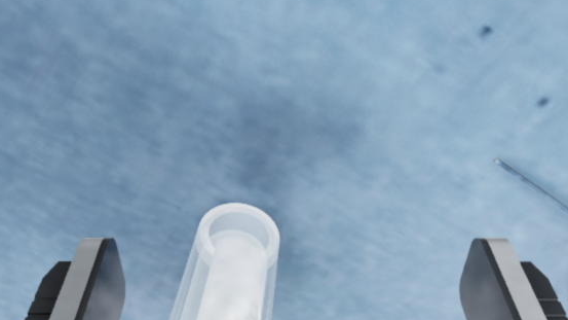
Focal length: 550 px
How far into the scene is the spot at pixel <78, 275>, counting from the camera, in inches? 4.6 inches
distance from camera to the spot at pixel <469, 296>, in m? 0.133 meters
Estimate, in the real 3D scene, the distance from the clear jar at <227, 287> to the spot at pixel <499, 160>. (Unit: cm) 19.4 centimeters
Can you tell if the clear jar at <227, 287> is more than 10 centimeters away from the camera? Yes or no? Yes
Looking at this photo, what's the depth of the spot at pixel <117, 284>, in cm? 13.2 centimeters
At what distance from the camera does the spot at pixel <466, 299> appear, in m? 0.135 meters
